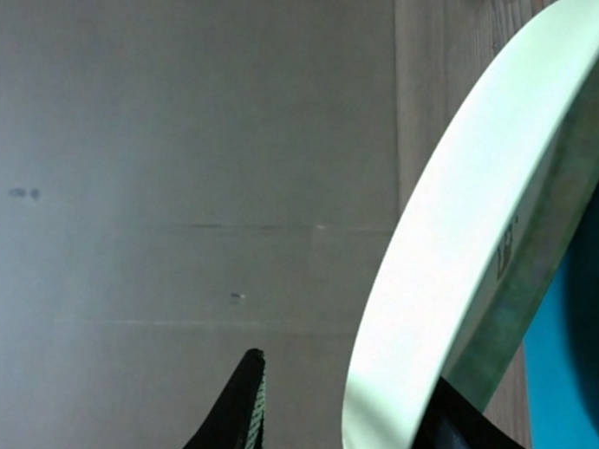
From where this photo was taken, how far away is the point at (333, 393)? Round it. 0.53 m
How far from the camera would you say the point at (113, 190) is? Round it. 0.54 m
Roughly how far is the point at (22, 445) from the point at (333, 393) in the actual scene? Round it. 0.41 m
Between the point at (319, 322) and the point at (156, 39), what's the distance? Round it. 0.47 m
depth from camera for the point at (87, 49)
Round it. 0.56 m
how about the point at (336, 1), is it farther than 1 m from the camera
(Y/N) N
